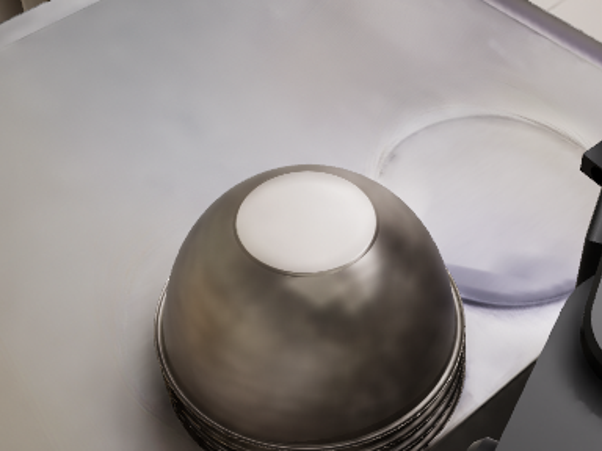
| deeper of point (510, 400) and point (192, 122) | point (192, 122) |
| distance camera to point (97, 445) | 58.8 cm |
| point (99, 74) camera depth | 80.9 cm |
